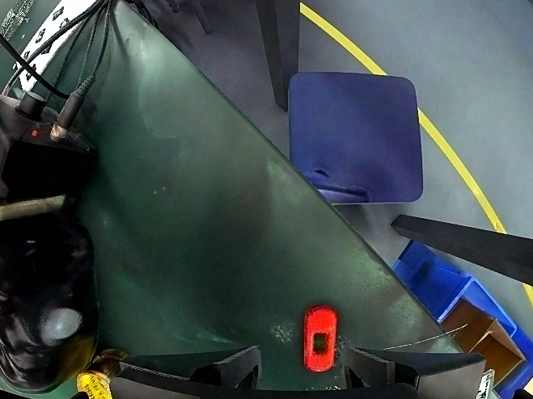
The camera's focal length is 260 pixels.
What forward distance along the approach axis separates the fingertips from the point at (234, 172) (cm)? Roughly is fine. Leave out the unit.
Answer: 6
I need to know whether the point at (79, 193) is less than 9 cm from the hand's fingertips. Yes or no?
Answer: no
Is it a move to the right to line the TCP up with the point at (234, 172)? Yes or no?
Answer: no
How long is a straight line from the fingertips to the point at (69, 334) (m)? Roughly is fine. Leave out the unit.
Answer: 0.18
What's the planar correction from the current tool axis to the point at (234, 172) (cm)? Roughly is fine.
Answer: 5 to the left and 10 up
